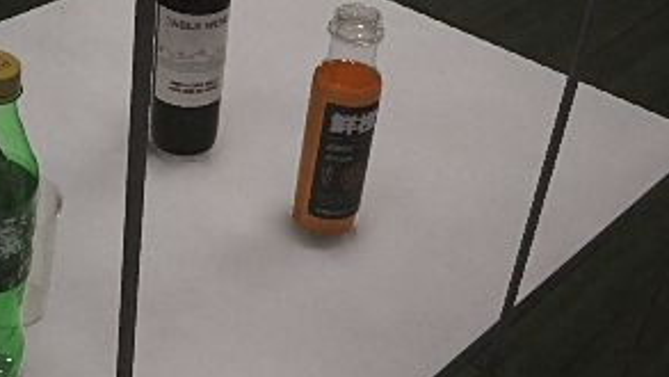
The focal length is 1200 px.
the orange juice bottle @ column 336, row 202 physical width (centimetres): 5
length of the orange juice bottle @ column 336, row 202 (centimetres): 19
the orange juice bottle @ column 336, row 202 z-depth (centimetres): 94
